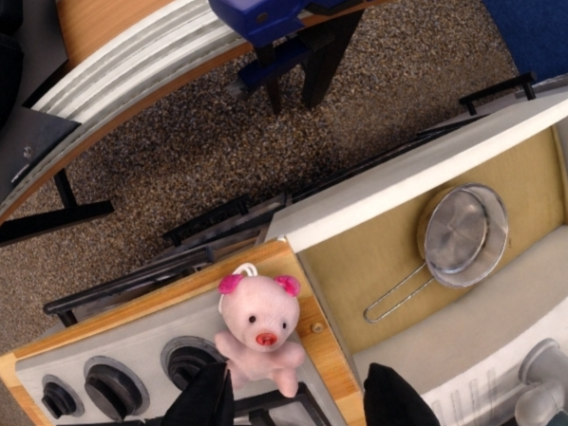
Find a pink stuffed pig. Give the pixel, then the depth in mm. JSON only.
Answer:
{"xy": [251, 303], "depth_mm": 132}

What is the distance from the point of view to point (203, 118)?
0.674 m

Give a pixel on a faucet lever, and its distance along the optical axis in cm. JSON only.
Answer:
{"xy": [541, 413], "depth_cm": 12.7}

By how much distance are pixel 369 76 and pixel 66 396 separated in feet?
2.581

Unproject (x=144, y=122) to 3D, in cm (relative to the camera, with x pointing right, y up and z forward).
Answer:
(-35.3, 22.8, 67.7)

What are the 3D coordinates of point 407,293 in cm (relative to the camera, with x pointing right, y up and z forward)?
(12.1, -7.9, 26.9)

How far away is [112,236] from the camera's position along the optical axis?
2.362 ft

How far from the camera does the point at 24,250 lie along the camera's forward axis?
0.737 metres

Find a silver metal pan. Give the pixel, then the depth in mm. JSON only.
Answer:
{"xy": [445, 236], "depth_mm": 258}

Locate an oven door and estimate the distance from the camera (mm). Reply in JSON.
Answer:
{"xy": [177, 249], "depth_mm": 535}

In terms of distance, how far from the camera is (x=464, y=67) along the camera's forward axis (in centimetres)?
63.6

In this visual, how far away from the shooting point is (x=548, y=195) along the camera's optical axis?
0.841 ft

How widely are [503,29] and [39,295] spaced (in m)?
1.673

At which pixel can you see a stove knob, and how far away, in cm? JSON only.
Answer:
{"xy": [107, 388], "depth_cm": 15.9}

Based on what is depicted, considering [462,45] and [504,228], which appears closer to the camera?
[504,228]

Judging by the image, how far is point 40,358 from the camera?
18.0 cm

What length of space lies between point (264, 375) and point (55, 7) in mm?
274

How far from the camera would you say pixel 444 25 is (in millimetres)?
620

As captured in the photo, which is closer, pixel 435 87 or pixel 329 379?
pixel 329 379

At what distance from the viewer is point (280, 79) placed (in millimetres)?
657

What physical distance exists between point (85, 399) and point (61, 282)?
784 millimetres
